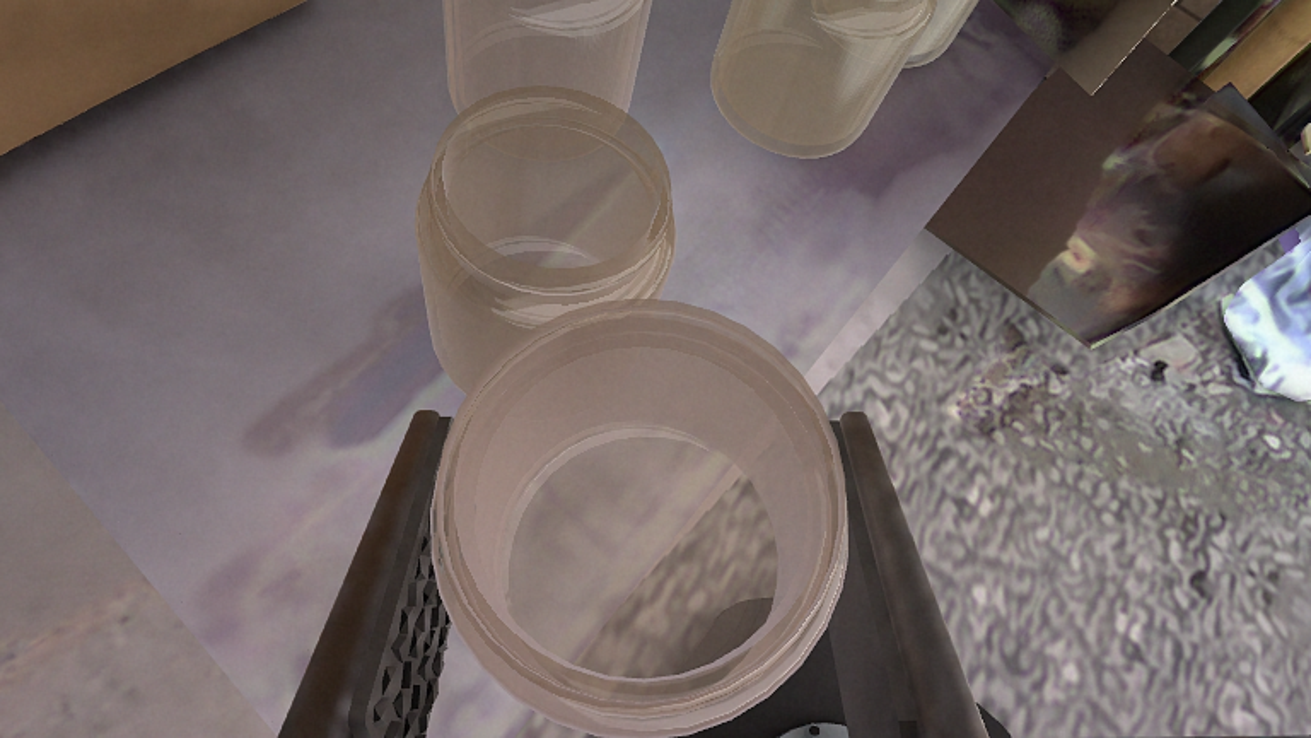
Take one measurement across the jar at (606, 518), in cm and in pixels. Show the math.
Actual size ~ 5.1 cm
Edges: (430, 518), (848, 518)
Size in the image = 848 - 430 = 418 px
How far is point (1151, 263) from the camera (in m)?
1.068
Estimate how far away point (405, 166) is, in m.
0.247
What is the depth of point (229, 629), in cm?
18.5
